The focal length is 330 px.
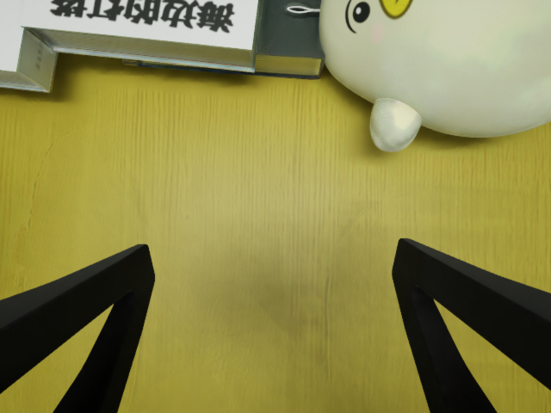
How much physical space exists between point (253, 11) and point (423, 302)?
0.22 metres

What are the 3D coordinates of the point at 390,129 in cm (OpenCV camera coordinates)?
(8.2, -5.5, 23.7)

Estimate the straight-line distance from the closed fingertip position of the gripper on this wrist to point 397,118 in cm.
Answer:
17.7

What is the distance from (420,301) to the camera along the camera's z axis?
89mm

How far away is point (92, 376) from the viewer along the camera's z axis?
8.1 cm

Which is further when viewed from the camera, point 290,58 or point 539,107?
point 290,58

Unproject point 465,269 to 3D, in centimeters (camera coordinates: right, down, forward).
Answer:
(4.0, 1.3, 6.9)

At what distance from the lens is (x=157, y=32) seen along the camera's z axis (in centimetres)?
23.3

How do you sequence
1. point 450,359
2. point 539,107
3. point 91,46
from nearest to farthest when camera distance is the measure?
1. point 450,359
2. point 539,107
3. point 91,46

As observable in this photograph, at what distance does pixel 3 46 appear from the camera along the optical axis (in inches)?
9.31

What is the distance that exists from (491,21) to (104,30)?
0.25 m

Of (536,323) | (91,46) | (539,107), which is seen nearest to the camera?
(536,323)

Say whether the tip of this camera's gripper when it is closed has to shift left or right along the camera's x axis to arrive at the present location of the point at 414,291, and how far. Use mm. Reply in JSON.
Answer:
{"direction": "right", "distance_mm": 39}

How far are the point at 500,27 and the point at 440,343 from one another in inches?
7.92

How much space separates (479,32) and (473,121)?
2.32 inches

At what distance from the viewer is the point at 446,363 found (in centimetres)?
8.0

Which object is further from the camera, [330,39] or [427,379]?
[330,39]

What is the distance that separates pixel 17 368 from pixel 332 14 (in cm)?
26.7

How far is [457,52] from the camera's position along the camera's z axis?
0.20 meters

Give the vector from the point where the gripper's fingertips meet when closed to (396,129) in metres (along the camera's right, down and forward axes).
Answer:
(0.087, -0.071, 0.132)

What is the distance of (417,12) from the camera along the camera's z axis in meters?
0.21

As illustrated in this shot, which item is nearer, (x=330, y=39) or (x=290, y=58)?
(x=330, y=39)

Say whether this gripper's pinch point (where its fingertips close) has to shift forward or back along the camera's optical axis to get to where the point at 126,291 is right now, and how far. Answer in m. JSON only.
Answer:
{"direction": "back", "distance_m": 0.017}

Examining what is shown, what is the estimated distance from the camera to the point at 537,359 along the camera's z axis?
4.9 cm

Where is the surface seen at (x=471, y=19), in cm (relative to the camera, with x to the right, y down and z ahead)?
(11.6, -11.0, 19.7)

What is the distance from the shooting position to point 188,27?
23.3cm

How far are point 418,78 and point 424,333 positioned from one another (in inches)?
7.43
